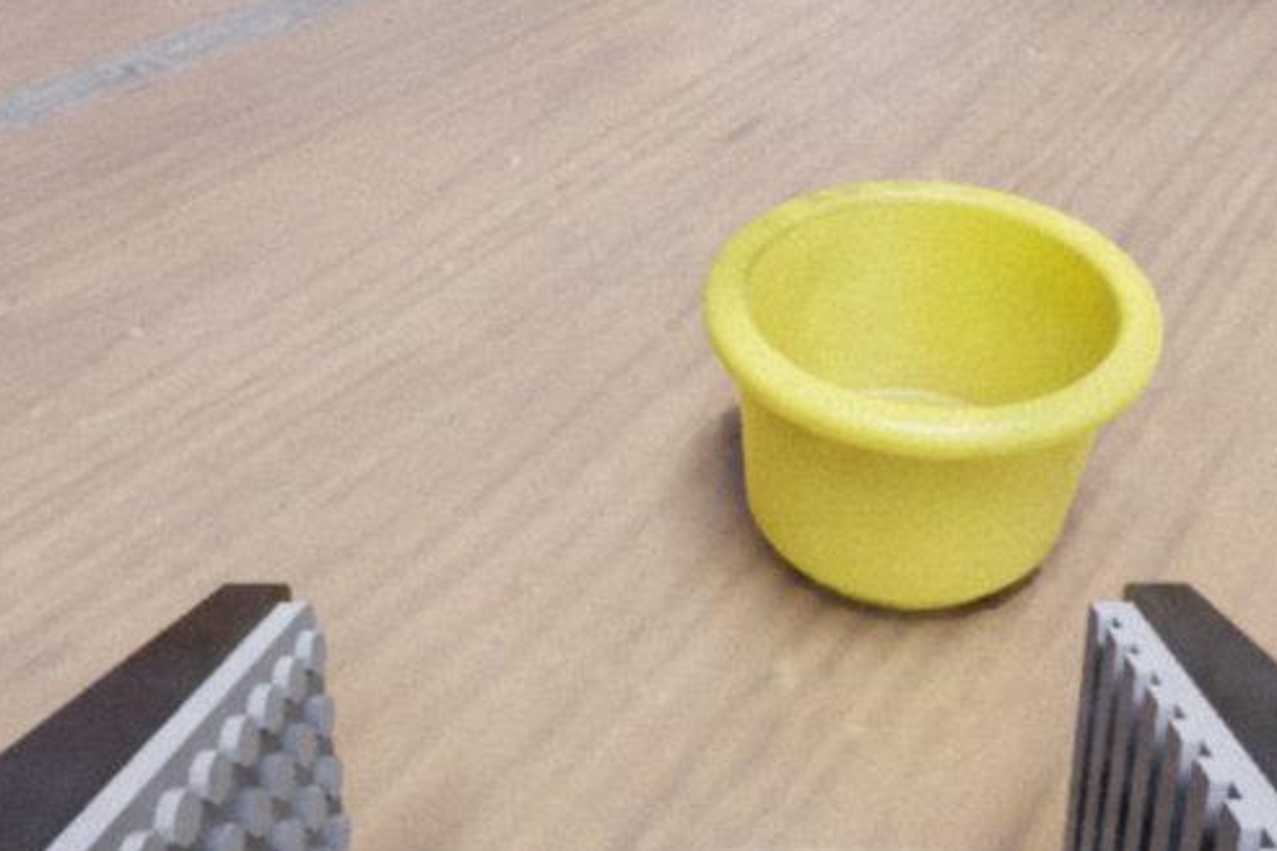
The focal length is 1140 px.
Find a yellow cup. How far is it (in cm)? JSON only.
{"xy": [946, 429], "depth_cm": 11.9}
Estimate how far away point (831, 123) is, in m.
0.25
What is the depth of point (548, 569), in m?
0.15
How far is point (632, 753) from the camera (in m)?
0.13
